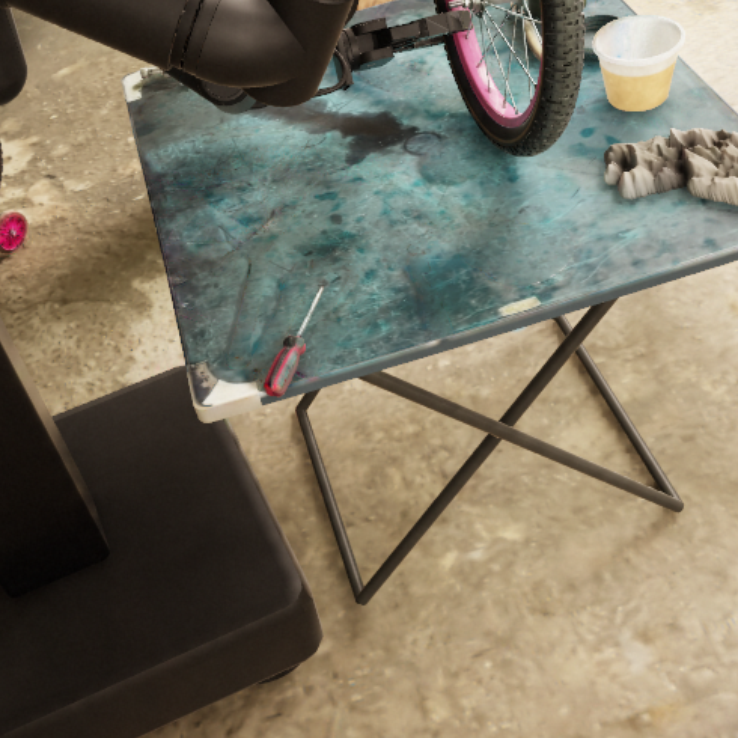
The direct distance between the point at (x=77, y=246) and the red handled screwdriver at (x=297, y=347) works out to 1.57 meters.
The segment joining the point at (x=148, y=265) and the plastic tub at (x=634, y=54) has a length of 1.37 meters.
The distance from the camera to the dirty grey rag at (x=658, y=166) comes out to 1.34 meters.
By my estimate, the red handled screwdriver at (x=297, y=347) is 1.21 meters from the camera.
From the dirty grey rag at (x=658, y=166) to the point at (x=142, y=336) it is 1.34 meters.
The front-to-back separation from the point at (x=535, y=268) back to the plastic tub at (x=634, y=54) is 0.22 meters.
Measured in 3D, the distance from the point at (x=207, y=231) to the point at (x=454, y=149) is 0.35 meters.
Out of the point at (x=454, y=149) and the point at (x=77, y=246), closest to the camera is the point at (x=454, y=149).
